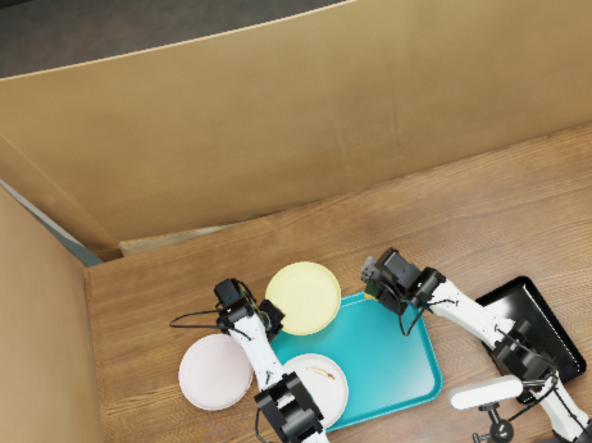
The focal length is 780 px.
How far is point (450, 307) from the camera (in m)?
1.523
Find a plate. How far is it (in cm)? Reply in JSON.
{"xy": [306, 304], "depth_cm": 189.0}
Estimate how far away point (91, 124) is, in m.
1.602
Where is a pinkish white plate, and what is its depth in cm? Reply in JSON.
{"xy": [217, 382], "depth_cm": 189.5}
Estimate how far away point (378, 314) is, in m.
1.922
